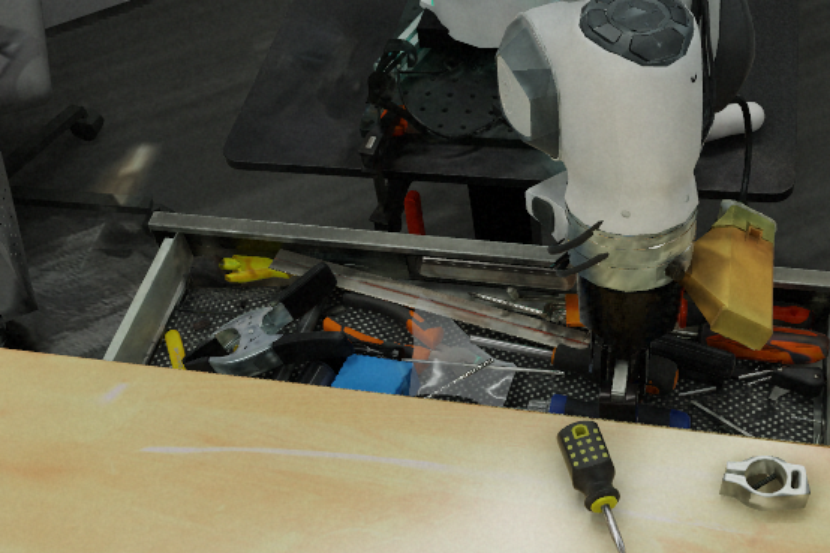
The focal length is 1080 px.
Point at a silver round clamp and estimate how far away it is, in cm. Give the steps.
Location: (734, 471)
Edge pixels: (722, 483), (808, 483)
Size in pixels = 808 - 722 = 86 px
Real size ~ 5.4 cm
Depth = focal length * real size / size in pixels = 1080 * 5.4 / 86 = 67.8 cm
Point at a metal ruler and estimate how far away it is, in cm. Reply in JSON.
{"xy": [462, 312], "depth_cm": 96.1}
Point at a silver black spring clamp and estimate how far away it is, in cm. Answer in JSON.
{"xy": [253, 325], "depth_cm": 93.8}
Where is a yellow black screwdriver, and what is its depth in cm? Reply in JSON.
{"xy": [582, 439], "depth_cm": 70.2}
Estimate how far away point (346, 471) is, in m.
0.74
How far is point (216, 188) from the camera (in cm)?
221.1
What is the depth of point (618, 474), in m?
0.72
